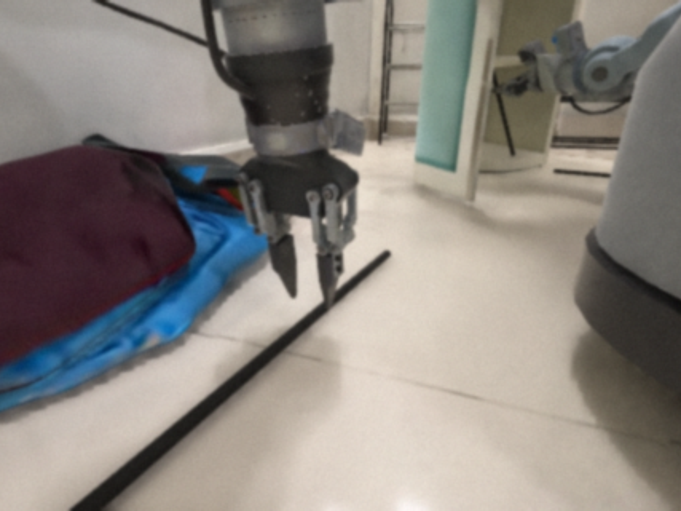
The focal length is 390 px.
which farther the black rod at x=161, y=443 vs the maroon cloth at x=94, y=221 - the maroon cloth
distance the maroon cloth at x=94, y=221 to the black rod at x=161, y=443 - 194mm
the surface at x=515, y=476 → the surface at x=227, y=82 length - 273mm
the surface at x=303, y=467 z distance from camera - 219mm
the surface at x=552, y=211 behind the surface at x=18, y=272 (depth) - 452mm
